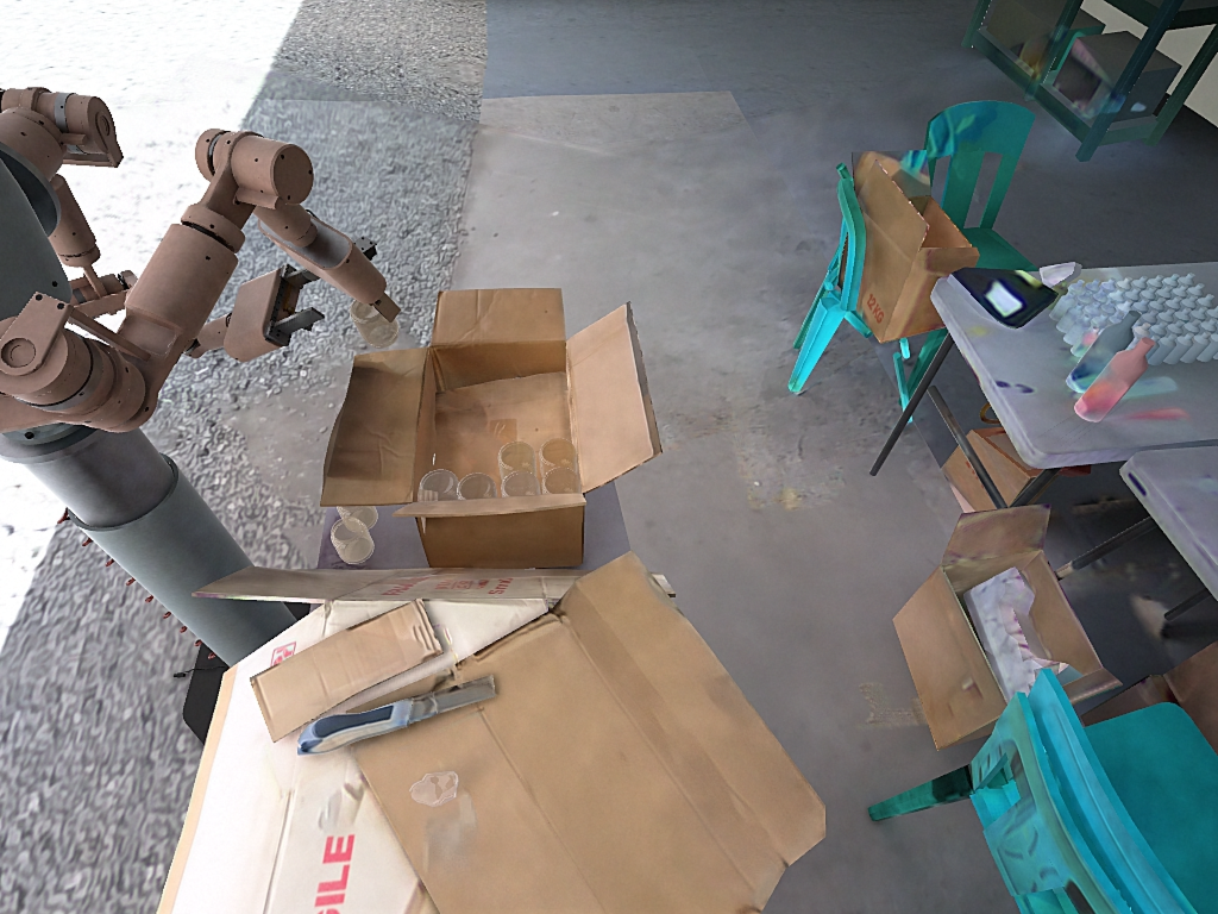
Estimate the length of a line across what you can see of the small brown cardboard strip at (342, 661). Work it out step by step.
Physical span ≈ 7.8 cm
Endpoints: (329, 636), (359, 693)
Apparent span = √((359 − 329)² + (693 − 636)²) = 64 px
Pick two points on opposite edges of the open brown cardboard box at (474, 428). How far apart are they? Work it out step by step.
Physical span ≈ 53.4 cm
Endpoints: (333, 428), (657, 428)
Apparent span = 657 − 333 = 324 px
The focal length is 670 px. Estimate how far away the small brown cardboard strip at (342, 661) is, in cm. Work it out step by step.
Depth = focal length × physical span / apparent span = 670 × 7.8 / 64 = 81.7 cm
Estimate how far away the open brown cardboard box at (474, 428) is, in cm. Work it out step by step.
Depth = focal length × physical span / apparent span = 670 × 53.4 / 324 = 110.4 cm
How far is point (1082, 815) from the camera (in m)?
0.926
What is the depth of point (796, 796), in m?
0.750
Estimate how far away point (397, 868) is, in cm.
69.3
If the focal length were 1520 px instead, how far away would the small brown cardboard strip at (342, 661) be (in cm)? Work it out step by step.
Depth = focal length × physical span / apparent span = 1520 × 7.8 / 64 = 185.2 cm
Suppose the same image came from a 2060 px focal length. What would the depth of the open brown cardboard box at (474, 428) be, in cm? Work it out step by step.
Depth = focal length × physical span / apparent span = 2060 × 53.4 / 324 = 339.5 cm
